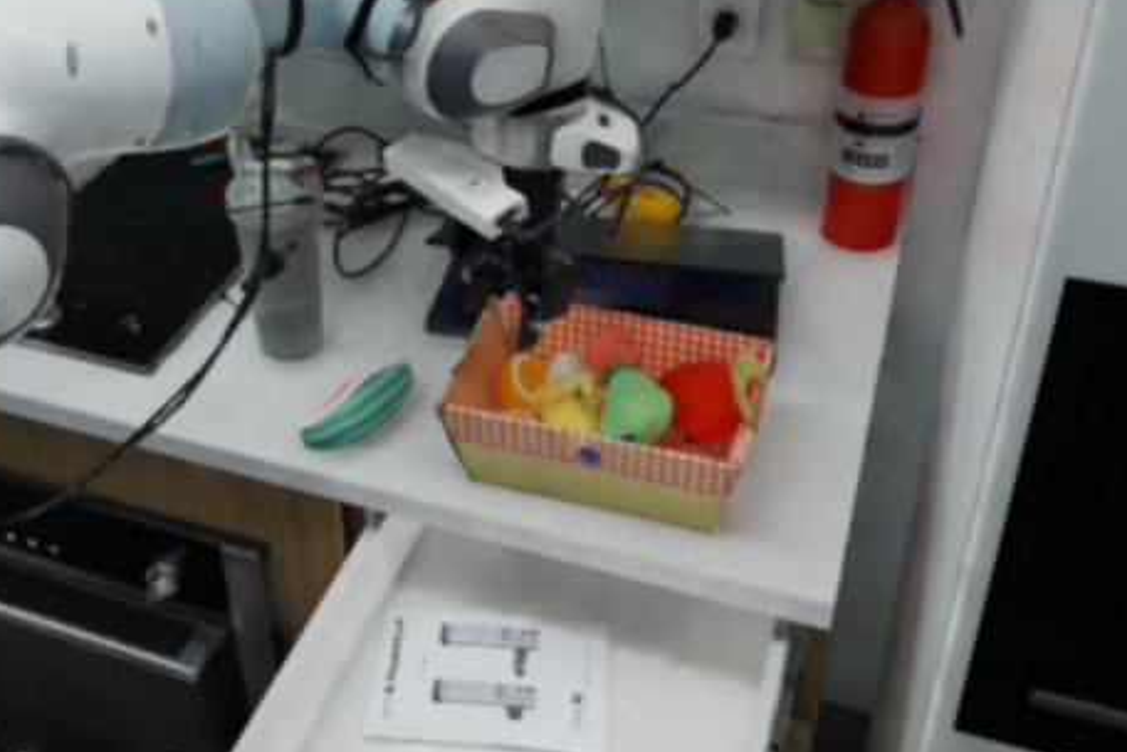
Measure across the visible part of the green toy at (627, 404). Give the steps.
Real size ≈ 6.0 cm
Edges: (603, 399), (671, 414)
Size in the image = √((671 - 603)² + (414 - 399)²) = 70 px
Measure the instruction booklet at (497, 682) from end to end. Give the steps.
Real size ≈ 21.0 cm
Edges: (376, 672), (605, 691)
Size in the image = √((605 - 376)² + (691 - 672)²) = 230 px
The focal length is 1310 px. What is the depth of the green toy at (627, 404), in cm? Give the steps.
Distance = focal length × real size / size in the image = 1310 × 6.0 / 70 = 112.3 cm
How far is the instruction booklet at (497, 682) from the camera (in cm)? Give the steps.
Distance = focal length × real size / size in the image = 1310 × 21.0 / 230 = 119.6 cm
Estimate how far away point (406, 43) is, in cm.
90.6
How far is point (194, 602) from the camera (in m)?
1.402
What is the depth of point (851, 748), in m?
1.941
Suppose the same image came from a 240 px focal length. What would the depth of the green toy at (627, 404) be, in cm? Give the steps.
Distance = focal length × real size / size in the image = 240 × 6.0 / 70 = 20.6 cm
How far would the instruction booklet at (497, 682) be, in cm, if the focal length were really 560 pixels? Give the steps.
Distance = focal length × real size / size in the image = 560 × 21.0 / 230 = 51.1 cm
